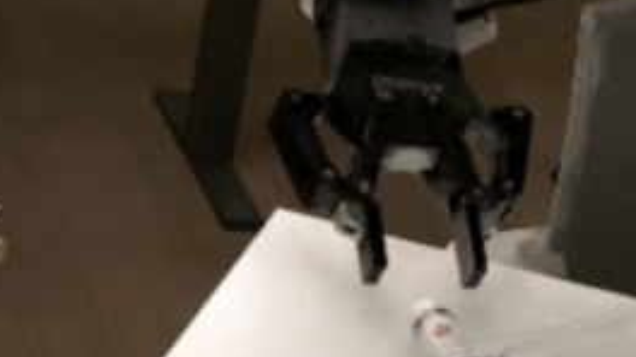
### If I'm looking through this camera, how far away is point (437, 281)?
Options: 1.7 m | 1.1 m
1.7 m

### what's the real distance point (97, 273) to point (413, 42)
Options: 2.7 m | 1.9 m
1.9 m

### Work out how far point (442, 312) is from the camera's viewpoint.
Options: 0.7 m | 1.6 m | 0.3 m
1.6 m

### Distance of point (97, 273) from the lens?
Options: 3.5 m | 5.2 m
3.5 m

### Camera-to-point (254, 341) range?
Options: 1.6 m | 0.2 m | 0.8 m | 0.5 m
1.6 m

